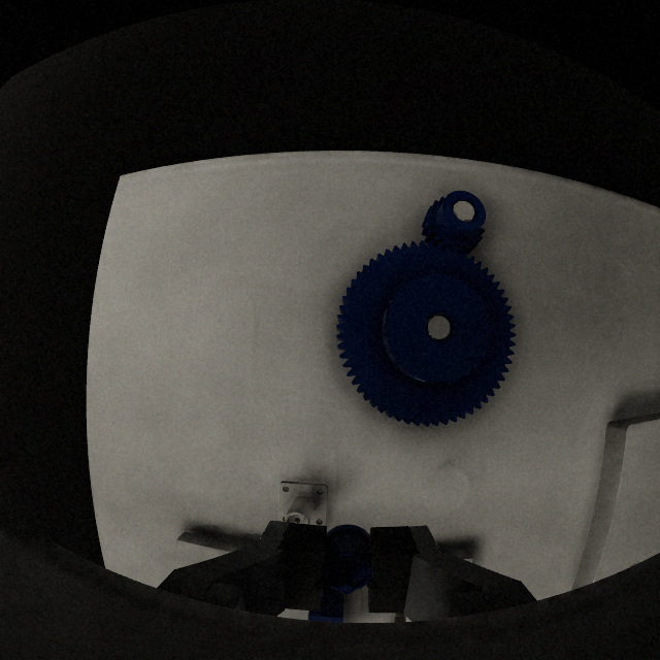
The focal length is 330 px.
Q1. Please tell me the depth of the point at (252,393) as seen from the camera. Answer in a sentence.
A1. The estimated depth of the point at (252,393) from the camera is 11.6 centimetres.

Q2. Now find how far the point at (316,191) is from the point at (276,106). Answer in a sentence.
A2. The segment joining the point at (276,106) and the point at (316,191) has a length of 6.2 centimetres.

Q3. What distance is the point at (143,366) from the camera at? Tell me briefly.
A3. The depth of the point at (143,366) is 12.0 centimetres.

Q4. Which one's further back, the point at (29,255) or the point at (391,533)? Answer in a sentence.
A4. Comparing the point at (391,533) and the point at (29,255), the more distant object is the point at (29,255).

